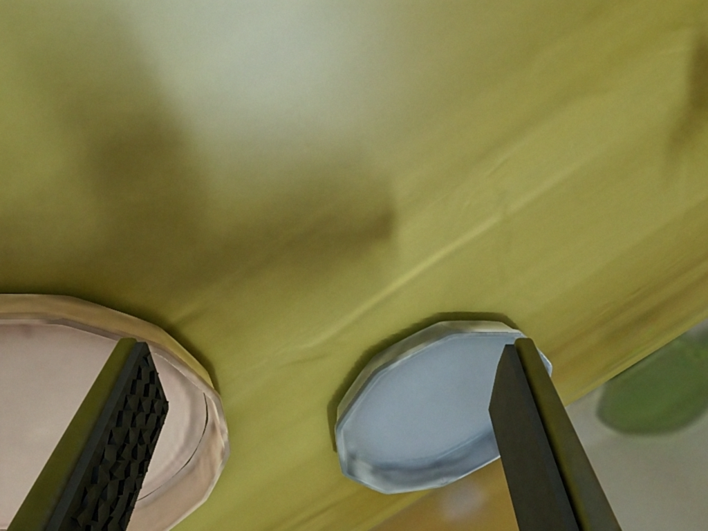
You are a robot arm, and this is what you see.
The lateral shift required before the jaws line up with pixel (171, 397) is 6.6 centimeters left.
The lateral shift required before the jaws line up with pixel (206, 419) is 5.6 centimeters left.
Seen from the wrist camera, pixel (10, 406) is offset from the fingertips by 11.5 centimeters left.
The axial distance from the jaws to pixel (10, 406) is 3.0 centimeters.
